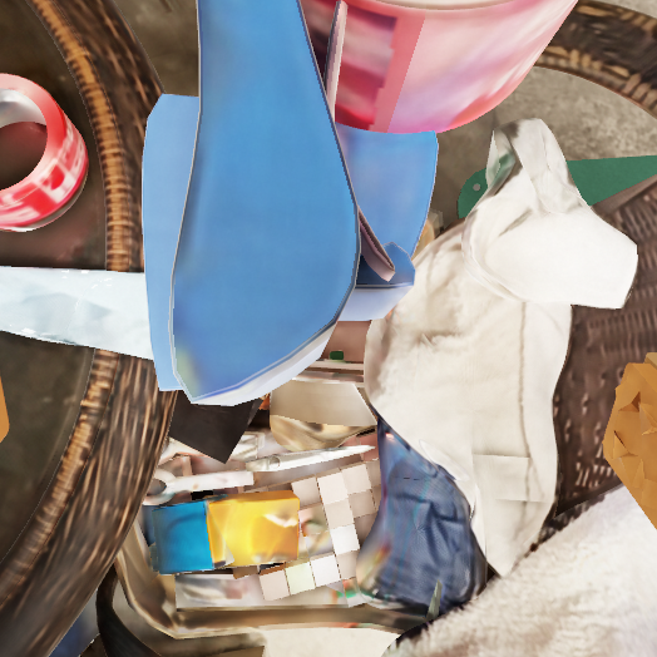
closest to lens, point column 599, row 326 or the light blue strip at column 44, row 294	The light blue strip at column 44, row 294
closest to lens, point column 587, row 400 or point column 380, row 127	Point column 380, row 127
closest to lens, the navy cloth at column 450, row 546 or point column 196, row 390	Point column 196, row 390
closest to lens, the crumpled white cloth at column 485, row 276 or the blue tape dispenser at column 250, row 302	The blue tape dispenser
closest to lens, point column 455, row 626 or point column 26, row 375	Point column 26, row 375
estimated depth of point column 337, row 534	55.4 centimeters
